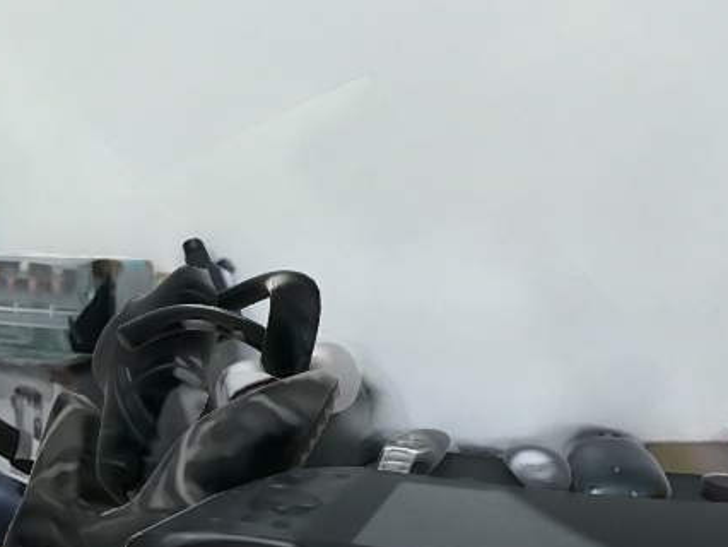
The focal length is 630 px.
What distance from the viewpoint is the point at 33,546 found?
245 millimetres

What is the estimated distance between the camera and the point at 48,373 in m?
0.34

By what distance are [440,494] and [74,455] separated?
6.99 inches

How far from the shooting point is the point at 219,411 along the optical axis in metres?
0.28

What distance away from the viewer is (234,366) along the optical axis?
34.0 centimetres

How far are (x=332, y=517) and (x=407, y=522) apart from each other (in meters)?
0.03

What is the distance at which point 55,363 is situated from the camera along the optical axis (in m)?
0.35

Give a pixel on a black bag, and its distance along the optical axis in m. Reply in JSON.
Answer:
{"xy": [168, 472], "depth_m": 0.261}

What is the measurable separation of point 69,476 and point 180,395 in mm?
72

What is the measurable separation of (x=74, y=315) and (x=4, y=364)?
0.182ft

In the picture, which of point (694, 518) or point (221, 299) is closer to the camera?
point (694, 518)

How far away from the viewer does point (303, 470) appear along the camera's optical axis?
0.29 m

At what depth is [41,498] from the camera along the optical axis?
0.850 ft

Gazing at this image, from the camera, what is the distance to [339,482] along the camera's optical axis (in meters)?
0.28

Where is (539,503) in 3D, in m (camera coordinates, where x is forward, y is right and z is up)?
(0.257, 0.077, -0.100)

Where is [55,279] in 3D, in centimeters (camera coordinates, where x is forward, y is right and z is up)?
(37.4, -19.8, -0.1)
